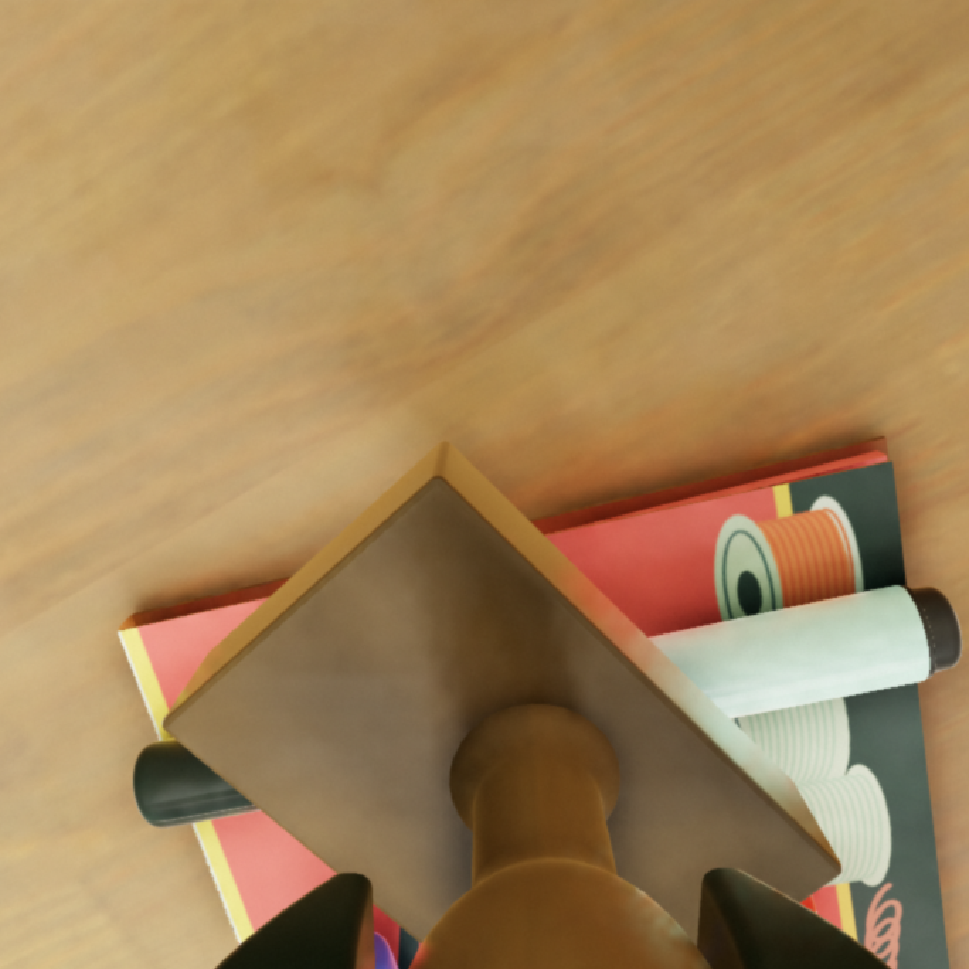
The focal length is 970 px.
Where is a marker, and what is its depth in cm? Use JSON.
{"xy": [778, 641], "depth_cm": 14.5}
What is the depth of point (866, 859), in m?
0.17
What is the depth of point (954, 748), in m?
0.18
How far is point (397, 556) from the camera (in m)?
0.10
